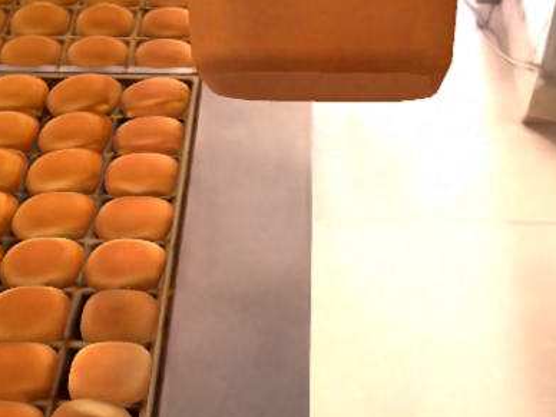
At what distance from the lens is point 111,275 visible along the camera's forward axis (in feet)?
2.241

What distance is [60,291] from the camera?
0.677m

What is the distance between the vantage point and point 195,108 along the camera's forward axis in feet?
2.654

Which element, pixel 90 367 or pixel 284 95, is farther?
pixel 90 367

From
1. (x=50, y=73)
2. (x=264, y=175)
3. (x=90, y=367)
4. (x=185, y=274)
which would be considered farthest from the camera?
(x=50, y=73)

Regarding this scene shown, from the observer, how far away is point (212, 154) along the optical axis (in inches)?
30.60

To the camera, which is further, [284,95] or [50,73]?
[50,73]

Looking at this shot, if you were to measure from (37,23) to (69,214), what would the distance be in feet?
0.860

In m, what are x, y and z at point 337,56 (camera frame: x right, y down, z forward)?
(0.011, -0.027, 0.156)

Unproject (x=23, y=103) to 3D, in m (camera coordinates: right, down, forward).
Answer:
(-0.232, -0.096, 0.809)

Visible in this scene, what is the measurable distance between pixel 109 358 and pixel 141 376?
0.084 ft

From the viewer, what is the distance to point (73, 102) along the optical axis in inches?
31.67

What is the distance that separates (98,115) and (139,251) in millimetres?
163

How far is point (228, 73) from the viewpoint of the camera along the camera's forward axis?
0.535ft

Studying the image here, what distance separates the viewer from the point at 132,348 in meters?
0.636

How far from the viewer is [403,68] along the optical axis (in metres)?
0.157

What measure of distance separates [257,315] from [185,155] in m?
0.177
